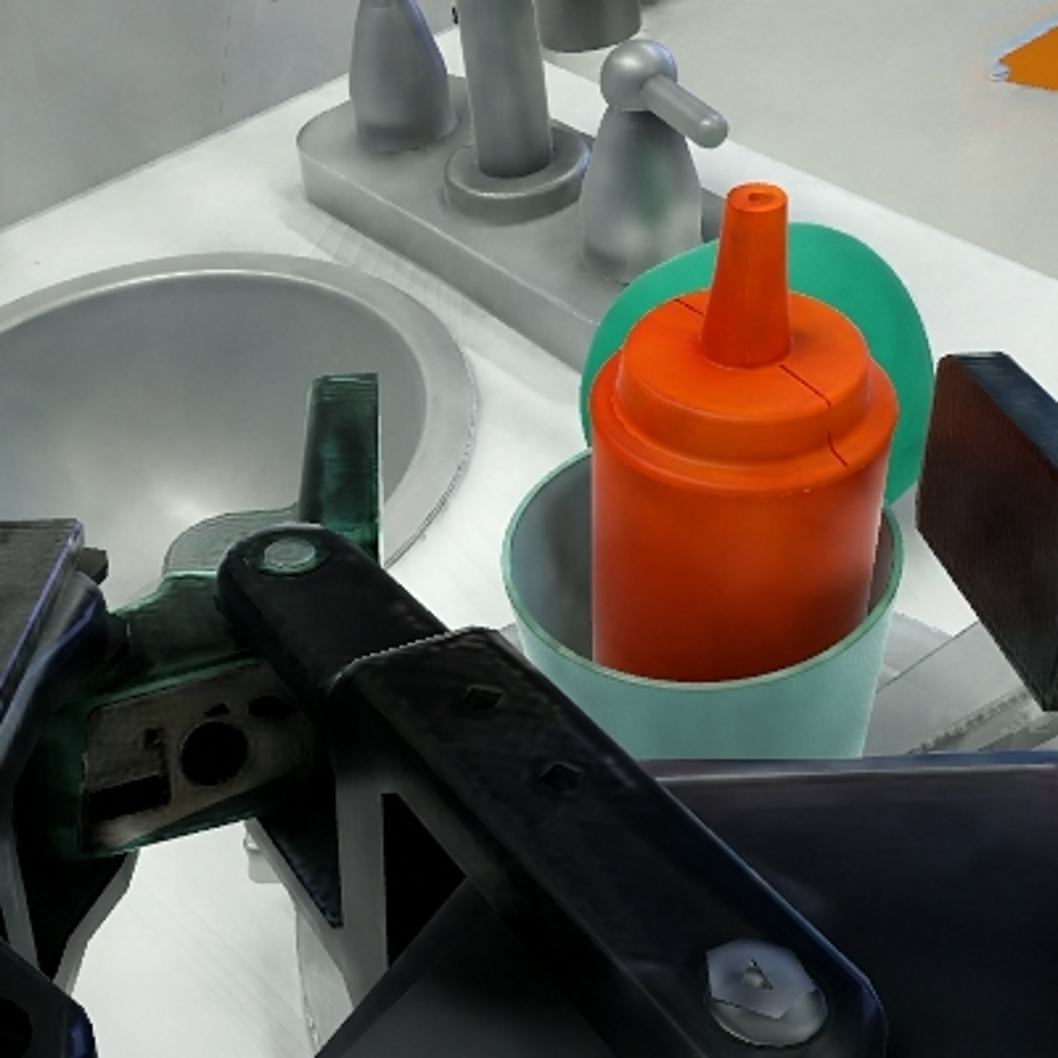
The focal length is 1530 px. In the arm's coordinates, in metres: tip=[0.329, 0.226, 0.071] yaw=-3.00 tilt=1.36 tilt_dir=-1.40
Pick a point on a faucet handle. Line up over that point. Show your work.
Faucet handle: pixel (408, 75)
Going straight down, the gripper lands at: (670, 881)
Error right in the picture ~ -0.029 m
Error up in the picture ~ 0.251 m
Picture right, in the arm's axes = (cos(yaw), sin(yaw)) = (cos(-3.00), sin(-3.00)) = (-0.990, -0.141)
Picture up, in the arm's axes = (-sin(yaw), cos(yaw)) = (0.141, -0.990)
Move = error right * picture right + error up * picture up = -0.029 * (-0.990, -0.141) + 0.251 * (0.141, -0.990) = (0.064, -0.244) m
Target = tip + move = (0.329, 0.226) + (0.064, -0.244) = (0.393, -0.018) m
Length of the move = sqrt(0.064**2 + (-0.244)**2) = 0.252 m
Lined up before the move (within 0.02 m)? 0.252 >= 0.02, so no
